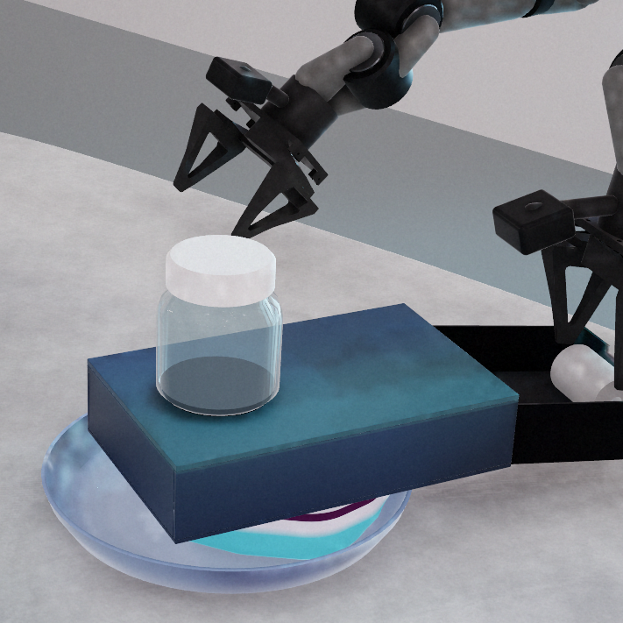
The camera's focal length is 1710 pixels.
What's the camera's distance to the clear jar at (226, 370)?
1.05 meters or so.
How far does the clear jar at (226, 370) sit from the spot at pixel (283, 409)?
About 0.05 meters apart.
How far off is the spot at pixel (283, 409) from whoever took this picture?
About 1.08 meters from the camera.
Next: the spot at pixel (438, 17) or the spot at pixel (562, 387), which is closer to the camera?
The spot at pixel (562, 387) is nearer the lens.
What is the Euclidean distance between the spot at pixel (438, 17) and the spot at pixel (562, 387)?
I'd say 0.45 meters.
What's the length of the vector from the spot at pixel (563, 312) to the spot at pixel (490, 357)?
Roughly 0.07 meters.
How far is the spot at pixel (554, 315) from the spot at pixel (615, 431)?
About 0.11 meters apart.
